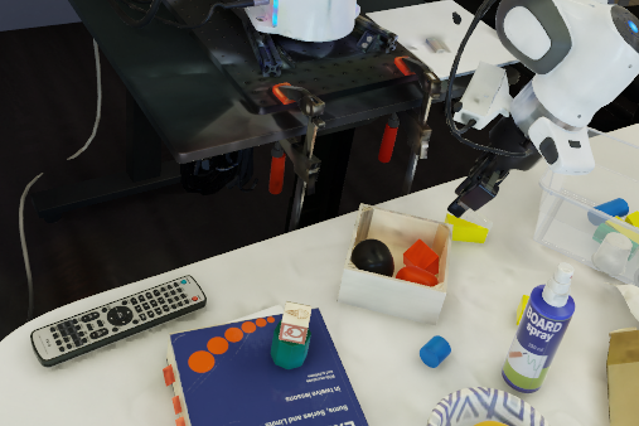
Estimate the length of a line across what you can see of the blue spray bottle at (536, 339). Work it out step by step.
Physical span ~ 4.9 cm
Endpoints: (517, 331), (558, 349)
Apparent span = sqrt((558 - 517)**2 + (349 - 331)**2) = 45 px
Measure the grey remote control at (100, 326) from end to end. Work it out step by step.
Physical span ~ 20.4 cm
Endpoints: (34, 352), (201, 289)
Apparent span = sqrt((201 - 34)**2 + (352 - 289)**2) = 178 px
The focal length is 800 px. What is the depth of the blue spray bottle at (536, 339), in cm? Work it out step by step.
Distance from the camera = focal length * physical span / apparent span = 800 * 4.9 / 45 = 87.1 cm
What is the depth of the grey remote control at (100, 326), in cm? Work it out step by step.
Distance from the camera = focal length * physical span / apparent span = 800 * 20.4 / 178 = 91.7 cm
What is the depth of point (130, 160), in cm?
214.7
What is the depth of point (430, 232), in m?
1.10
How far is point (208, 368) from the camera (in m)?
0.87
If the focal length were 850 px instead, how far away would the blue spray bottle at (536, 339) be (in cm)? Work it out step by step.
Distance from the camera = focal length * physical span / apparent span = 850 * 4.9 / 45 = 92.6 cm
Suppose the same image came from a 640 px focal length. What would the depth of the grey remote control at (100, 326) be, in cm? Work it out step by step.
Distance from the camera = focal length * physical span / apparent span = 640 * 20.4 / 178 = 73.3 cm
